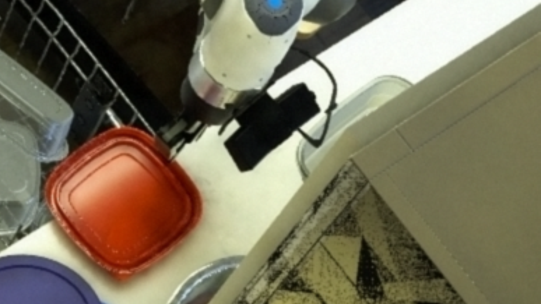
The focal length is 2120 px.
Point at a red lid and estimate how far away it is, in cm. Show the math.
Pixel: (115, 218)
Endpoints: (75, 152), (173, 249)
Apparent size = √((173 - 75)² + (249 - 152)²) = 138 px
True size ≈ 17.1 cm
Depth = focal length · true size / apparent size = 2120 · 17.1 / 138 = 262.7 cm
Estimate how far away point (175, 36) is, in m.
3.808
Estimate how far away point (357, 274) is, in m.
1.344
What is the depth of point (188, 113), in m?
2.480
